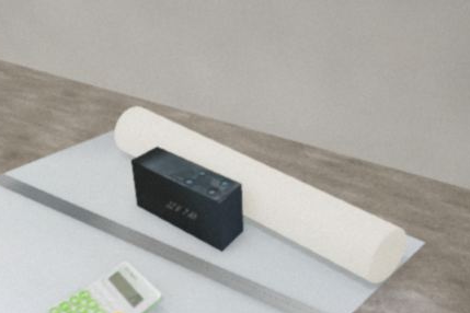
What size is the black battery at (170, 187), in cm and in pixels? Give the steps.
Real size ≈ 21.4 cm
Endpoints: (132, 168), (242, 223)
Size in pixels = √((242 − 132)² + (223 − 168)²) = 123 px
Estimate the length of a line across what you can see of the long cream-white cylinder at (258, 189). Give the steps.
Real size ≈ 8.9 cm
Endpoints: (246, 216), (270, 167)
Size in pixels = √((270 − 246)² + (216 − 167)²) = 55 px
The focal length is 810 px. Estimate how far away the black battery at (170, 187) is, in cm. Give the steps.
Depth = focal length × real size ÷ size in pixels = 810 × 21.4 ÷ 123 = 140.9 cm
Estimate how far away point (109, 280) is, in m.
1.227
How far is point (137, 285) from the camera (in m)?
1.199
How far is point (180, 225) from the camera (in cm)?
135.9
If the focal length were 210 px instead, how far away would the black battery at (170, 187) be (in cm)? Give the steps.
Depth = focal length × real size ÷ size in pixels = 210 × 21.4 ÷ 123 = 36.5 cm
